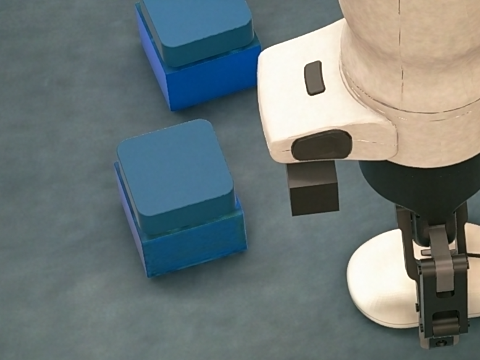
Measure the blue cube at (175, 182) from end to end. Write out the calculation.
Real size ≈ 8.2 cm
Edges: (160, 129), (198, 263)
Size in pixels = sqrt((198 - 160)^2 + (263 - 129)^2) = 139 px
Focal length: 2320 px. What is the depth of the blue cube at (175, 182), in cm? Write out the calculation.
Distance from the camera = focal length * real size / size in pixels = 2320 * 8.2 / 139 = 136.9 cm
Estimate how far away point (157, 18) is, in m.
1.41
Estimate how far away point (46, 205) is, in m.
1.41
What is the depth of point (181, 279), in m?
1.37
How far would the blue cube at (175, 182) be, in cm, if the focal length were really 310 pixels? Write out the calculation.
Distance from the camera = focal length * real size / size in pixels = 310 * 8.2 / 139 = 18.3 cm
